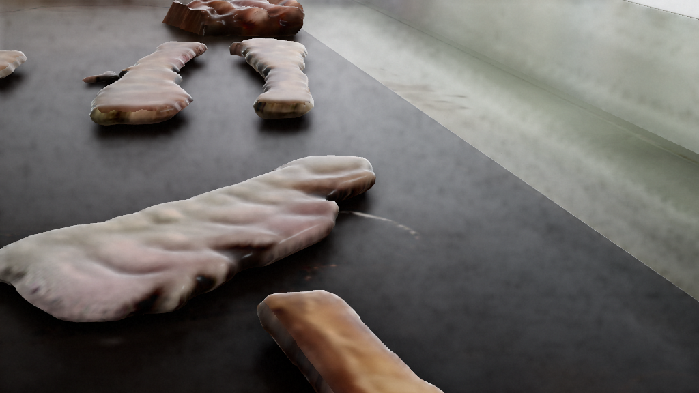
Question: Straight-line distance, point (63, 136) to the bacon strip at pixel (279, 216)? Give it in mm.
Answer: 137

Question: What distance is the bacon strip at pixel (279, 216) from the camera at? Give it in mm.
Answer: 254

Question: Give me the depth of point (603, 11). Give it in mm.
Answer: 437

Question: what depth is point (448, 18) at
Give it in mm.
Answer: 613

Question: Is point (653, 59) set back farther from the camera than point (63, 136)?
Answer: Yes

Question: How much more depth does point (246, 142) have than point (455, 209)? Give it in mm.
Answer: 61

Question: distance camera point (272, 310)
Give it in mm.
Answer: 201

